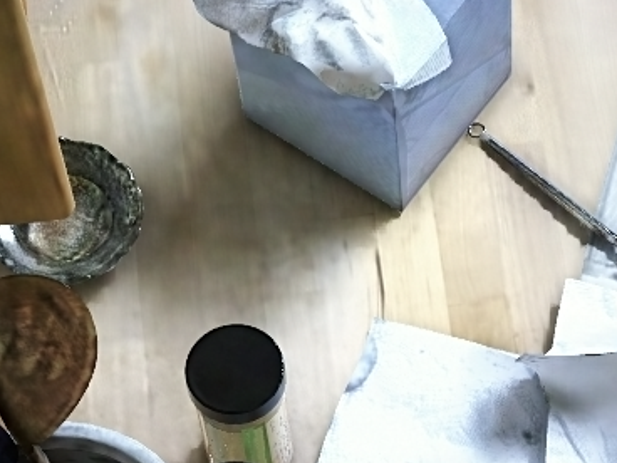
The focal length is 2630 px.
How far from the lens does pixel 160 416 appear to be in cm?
142.2

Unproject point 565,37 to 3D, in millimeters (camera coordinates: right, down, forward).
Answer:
(149, -112, 1520)

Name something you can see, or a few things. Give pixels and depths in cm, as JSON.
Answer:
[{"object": "white tissue", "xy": [404, 44], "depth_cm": 136.4}, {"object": "thin utensil", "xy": [604, 232], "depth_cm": 144.6}, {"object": "wooden spoon", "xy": [4, 322], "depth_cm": 117.4}]

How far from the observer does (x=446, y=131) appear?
1.463 meters

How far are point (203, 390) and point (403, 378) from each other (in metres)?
0.150

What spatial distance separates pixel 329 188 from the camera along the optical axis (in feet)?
4.862

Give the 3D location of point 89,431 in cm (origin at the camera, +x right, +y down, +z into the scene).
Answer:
(-10.2, 9.4, 122.6)

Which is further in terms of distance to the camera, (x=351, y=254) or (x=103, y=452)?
(x=351, y=254)

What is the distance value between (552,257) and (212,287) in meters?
0.189

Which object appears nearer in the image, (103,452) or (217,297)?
(103,452)

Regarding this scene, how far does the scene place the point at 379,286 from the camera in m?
1.451

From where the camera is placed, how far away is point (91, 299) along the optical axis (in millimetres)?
1458

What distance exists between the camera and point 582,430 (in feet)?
4.506

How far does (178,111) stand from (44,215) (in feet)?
0.870

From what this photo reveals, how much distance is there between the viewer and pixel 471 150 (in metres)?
1.488

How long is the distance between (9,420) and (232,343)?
0.152 metres

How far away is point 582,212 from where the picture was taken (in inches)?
57.20

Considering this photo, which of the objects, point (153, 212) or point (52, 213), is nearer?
point (52, 213)
